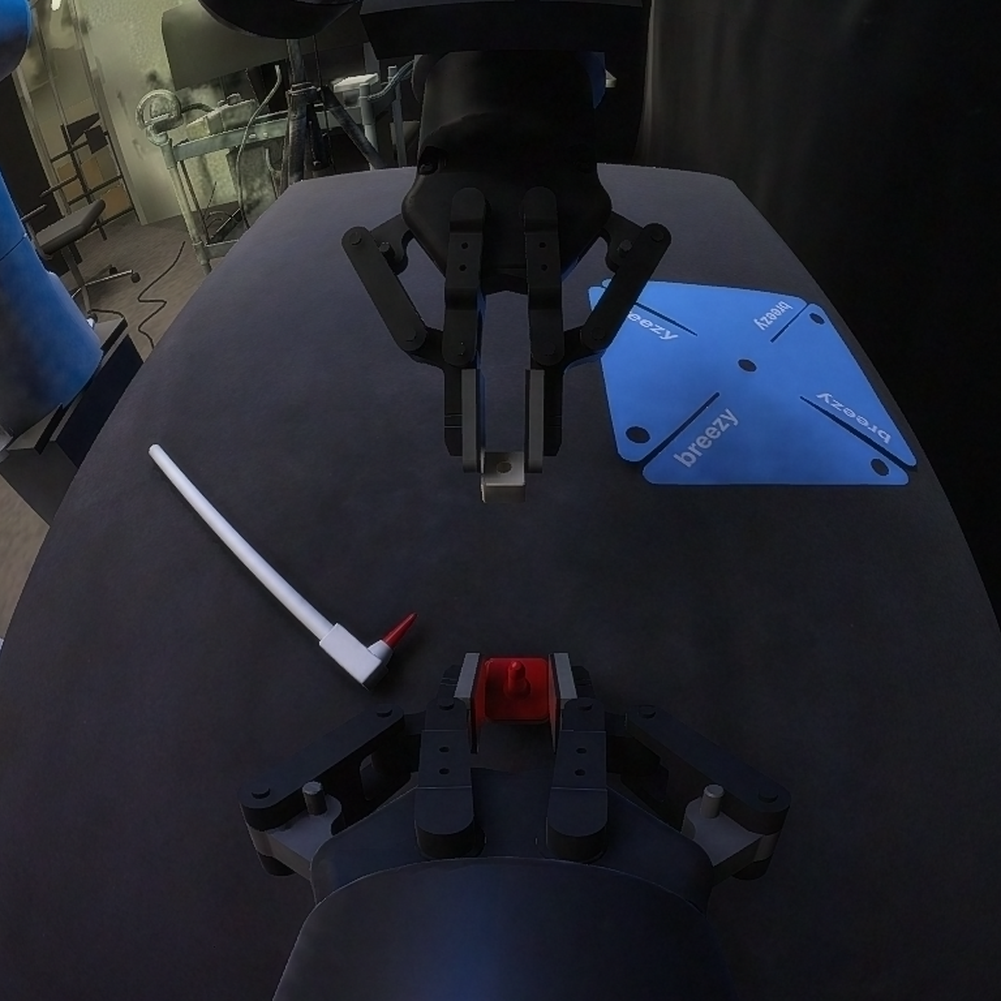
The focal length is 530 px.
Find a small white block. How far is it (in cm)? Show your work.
Position in the image: (506, 468)
Opposite edges: (503, 452), (503, 502)
Size in pixels = 502 - 452 = 50 px
True size ≈ 1.9 cm
Distance from the camera = focal length · true size / size in pixels = 530 · 1.9 / 50 = 20.1 cm
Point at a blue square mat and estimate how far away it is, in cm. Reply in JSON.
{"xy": [661, 361], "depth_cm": 33.6}
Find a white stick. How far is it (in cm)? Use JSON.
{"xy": [372, 665], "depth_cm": 20.4}
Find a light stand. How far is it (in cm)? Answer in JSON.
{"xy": [312, 146], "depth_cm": 67.9}
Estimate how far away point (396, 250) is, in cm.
18.9
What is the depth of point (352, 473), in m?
0.281
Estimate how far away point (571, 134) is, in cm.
16.5
